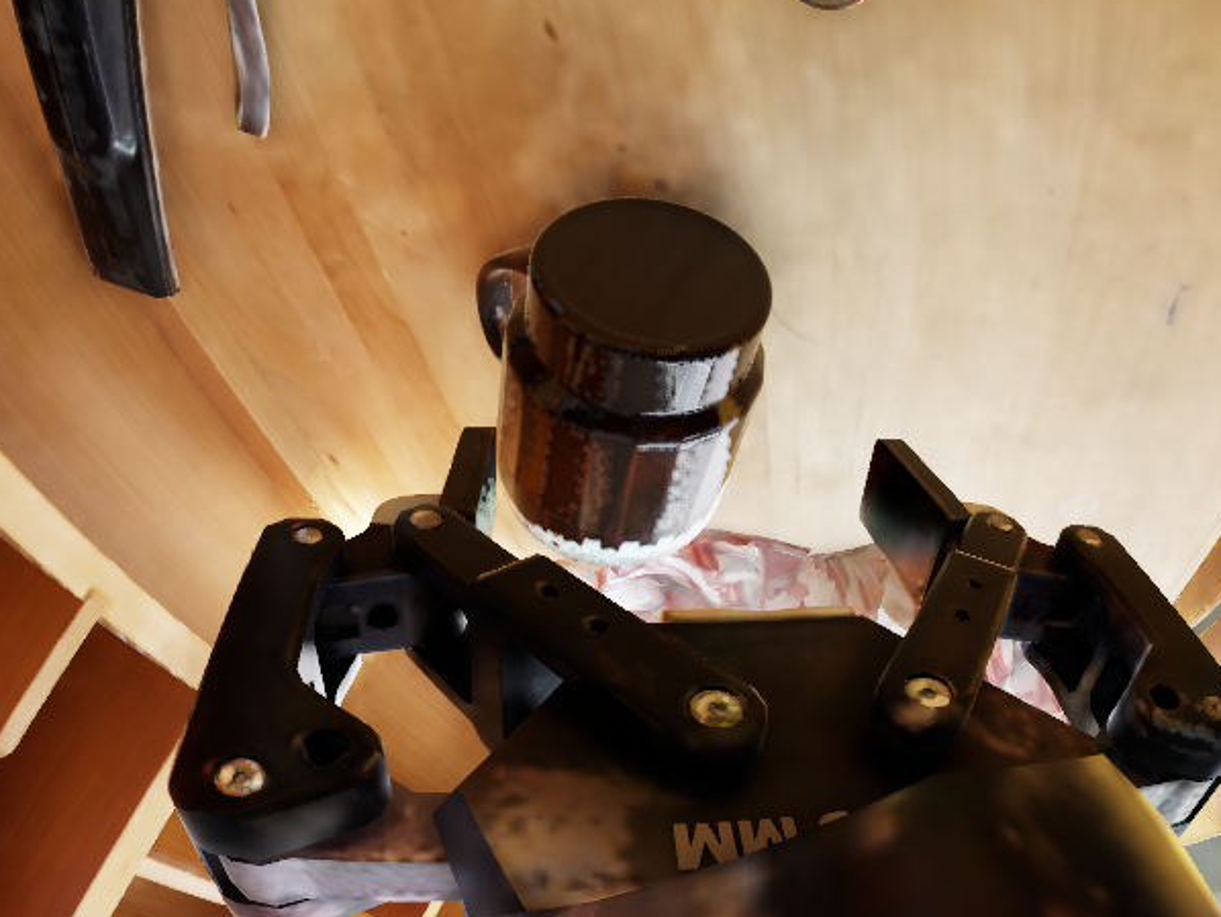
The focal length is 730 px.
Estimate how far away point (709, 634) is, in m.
0.09
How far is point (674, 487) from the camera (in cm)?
18.8
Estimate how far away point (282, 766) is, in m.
0.07
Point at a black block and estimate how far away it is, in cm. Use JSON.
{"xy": [76, 17], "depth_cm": 19.1}
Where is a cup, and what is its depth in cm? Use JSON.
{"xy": [591, 374], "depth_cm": 16.5}
